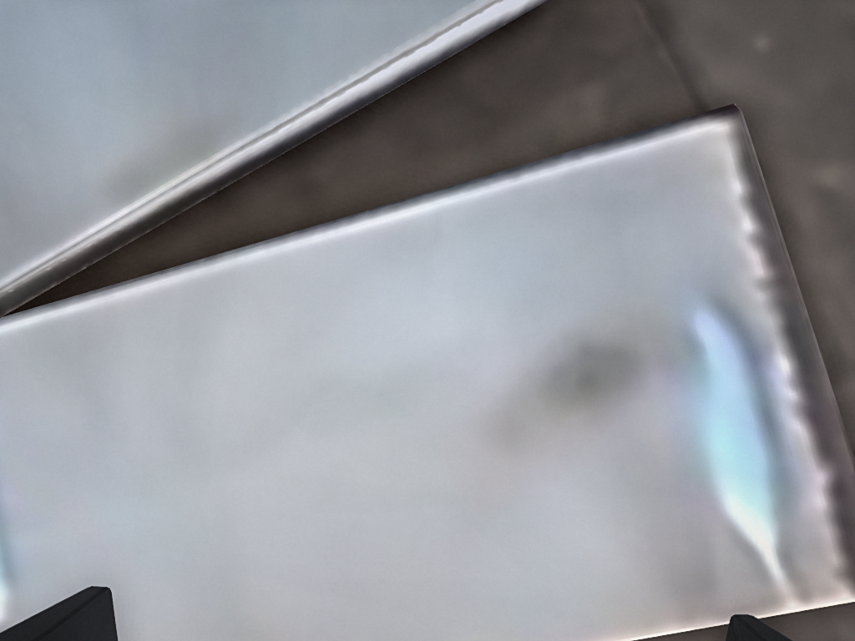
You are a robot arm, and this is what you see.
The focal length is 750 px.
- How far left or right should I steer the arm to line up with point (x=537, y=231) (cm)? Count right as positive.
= 1.8
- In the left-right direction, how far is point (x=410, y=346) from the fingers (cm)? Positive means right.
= -0.2
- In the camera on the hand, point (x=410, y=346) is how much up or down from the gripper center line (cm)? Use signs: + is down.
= -3.5
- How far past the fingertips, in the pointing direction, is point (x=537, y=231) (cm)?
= 2.9
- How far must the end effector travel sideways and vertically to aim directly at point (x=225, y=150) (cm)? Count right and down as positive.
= -3.4, -6.5
